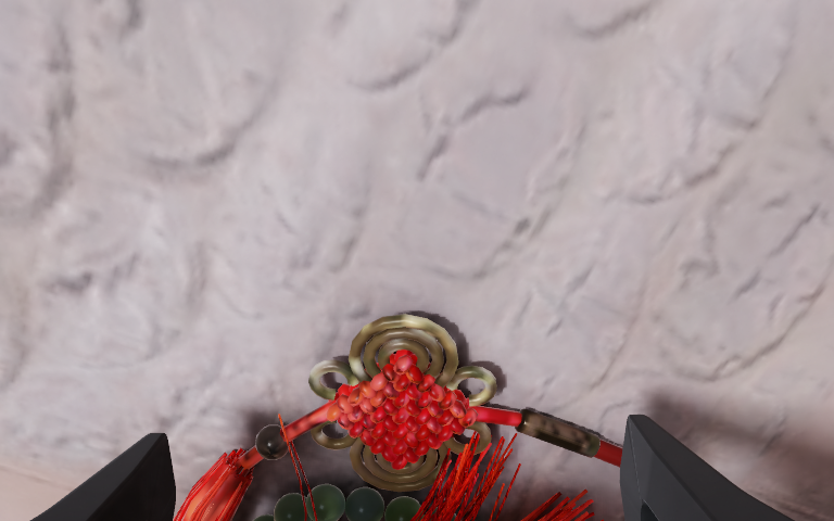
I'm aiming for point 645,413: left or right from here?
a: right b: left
a
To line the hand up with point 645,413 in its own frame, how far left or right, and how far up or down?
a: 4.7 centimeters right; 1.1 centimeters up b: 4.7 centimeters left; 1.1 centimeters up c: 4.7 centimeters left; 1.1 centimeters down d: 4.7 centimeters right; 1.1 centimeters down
d
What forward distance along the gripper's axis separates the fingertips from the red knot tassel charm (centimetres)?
1.8 centimeters
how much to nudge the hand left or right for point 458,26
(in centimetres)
1.0 centimeters right
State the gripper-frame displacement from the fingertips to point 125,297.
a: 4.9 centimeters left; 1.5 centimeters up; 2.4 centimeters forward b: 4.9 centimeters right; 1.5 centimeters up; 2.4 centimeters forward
a
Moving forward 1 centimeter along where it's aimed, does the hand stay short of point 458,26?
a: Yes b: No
a
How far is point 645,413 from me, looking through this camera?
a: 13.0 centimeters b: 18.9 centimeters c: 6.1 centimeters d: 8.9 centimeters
b
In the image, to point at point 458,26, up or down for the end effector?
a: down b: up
b
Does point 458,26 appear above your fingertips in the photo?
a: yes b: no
a
